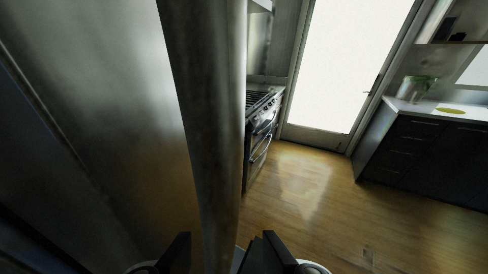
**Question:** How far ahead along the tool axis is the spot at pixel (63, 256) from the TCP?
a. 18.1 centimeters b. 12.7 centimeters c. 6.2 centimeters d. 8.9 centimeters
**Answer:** a. 18.1 centimeters

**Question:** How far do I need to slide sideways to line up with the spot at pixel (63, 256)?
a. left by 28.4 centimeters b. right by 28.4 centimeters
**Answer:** a. left by 28.4 centimeters

